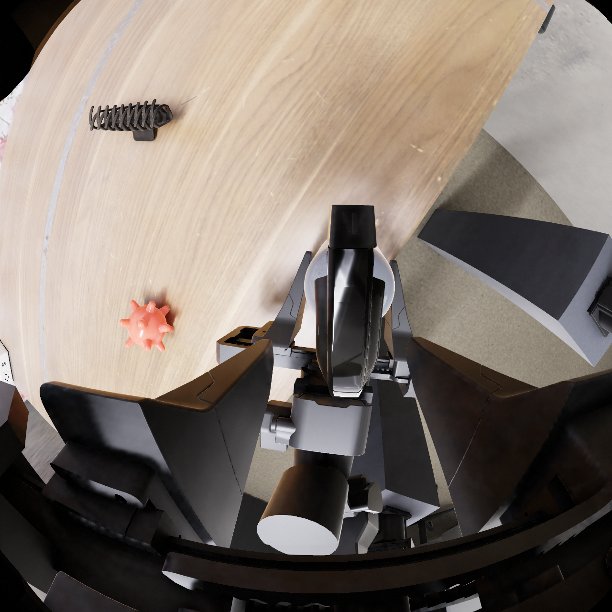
Between the red spiky ball at pixel (144, 318) and the black hair clip at pixel (149, 117), the distance is 0.229 meters.
Looking through the camera, the surface at (438, 582) is about 0.020 meters away.
Of the red spiky ball at pixel (144, 318) and the surface at (489, 101), nearest the camera position is the surface at (489, 101).
The black hair clip at pixel (149, 117) lies at roughly 0.237 meters from the camera.
